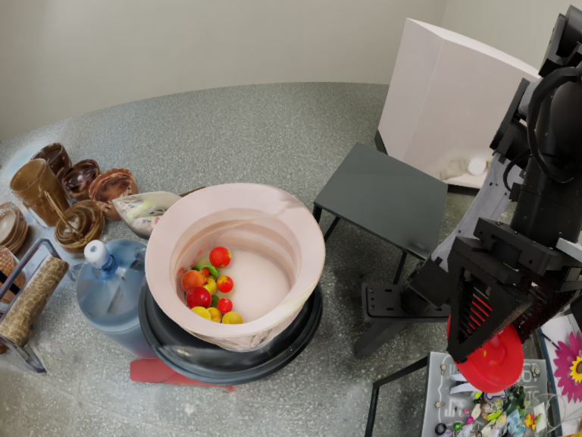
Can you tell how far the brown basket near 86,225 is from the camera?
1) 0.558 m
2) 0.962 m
2) 0.962 m
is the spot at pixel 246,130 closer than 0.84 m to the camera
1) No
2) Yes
1) No
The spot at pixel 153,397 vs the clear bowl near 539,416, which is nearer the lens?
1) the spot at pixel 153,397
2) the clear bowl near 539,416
2) the clear bowl near 539,416
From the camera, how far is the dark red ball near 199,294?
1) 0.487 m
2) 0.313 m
2) 0.313 m
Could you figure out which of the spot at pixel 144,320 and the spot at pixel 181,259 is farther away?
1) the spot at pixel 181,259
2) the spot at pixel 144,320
2) the spot at pixel 144,320
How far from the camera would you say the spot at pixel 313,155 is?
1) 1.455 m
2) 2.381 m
1) 1.455 m
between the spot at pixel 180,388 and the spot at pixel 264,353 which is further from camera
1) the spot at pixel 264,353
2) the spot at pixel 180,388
2) the spot at pixel 180,388
